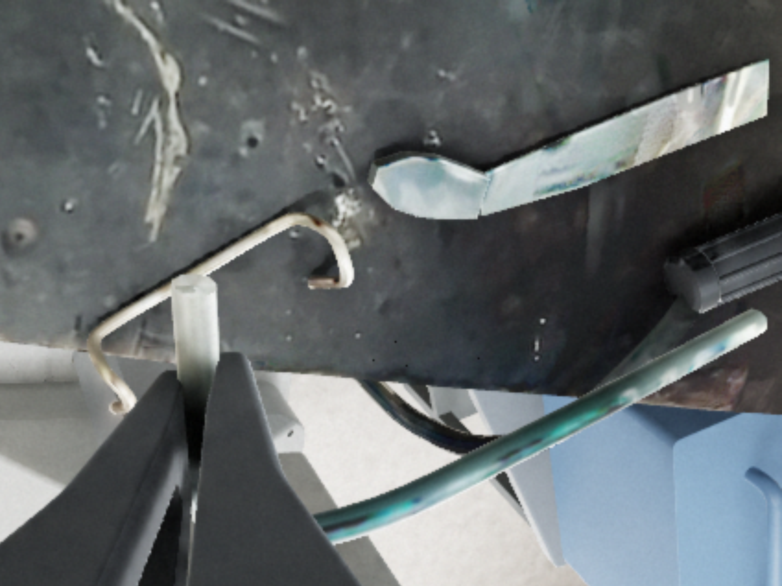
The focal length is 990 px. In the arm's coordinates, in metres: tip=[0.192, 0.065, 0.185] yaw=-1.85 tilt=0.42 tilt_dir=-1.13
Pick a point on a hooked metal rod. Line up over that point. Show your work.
Hooked metal rod: at (268, 227)
Going straight down, the gripper lands at: (53, 100)
Error right in the image ≈ 0.065 m
Error up in the image ≈ -0.046 m
Image right, in the arm's axes = (cos(yaw), sin(yaw)) = (cos(-1.85), sin(-1.85)) = (-0.276, -0.961)
Image up, in the arm's axes = (-sin(yaw), cos(yaw)) = (0.961, -0.276)
Move = error right · image right + error up · image up = 0.065 · (-0.276, -0.961) + (-0.046) · (0.961, -0.276) = (-0.062, -0.050) m
New position = tip + move = (0.192, 0.065) + (-0.062, -0.050) = (0.130, 0.015) m
Length of the move = √((-0.062)² + (-0.050)²) = 0.080 m
Already lined up (within 0.02 m)? 0.080 ≥ 0.02, so no
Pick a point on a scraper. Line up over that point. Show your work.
Scraper: at (698, 104)
Going straight down, the gripper lands at: (53, 100)
Error right in the image ≈ 0.232 m
Error up in the image ≈ -0.016 m
Image right, in the arm's axes = (cos(yaw), sin(yaw)) = (cos(-1.85), sin(-1.85)) = (-0.276, -0.961)
Image up, in the arm's axes = (-sin(yaw), cos(yaw)) = (0.961, -0.276)
Move = error right · image right + error up · image up = 0.232 · (-0.276, -0.961) + (-0.016) · (0.961, -0.276) = (-0.079, -0.219) m
New position = tip + move = (0.192, 0.065) + (-0.079, -0.219) = (0.113, -0.154) m
Length of the move = √((-0.079)² + (-0.219)²) = 0.233 m
Already lined up (within 0.02 m)? 0.233 ≥ 0.02, so no
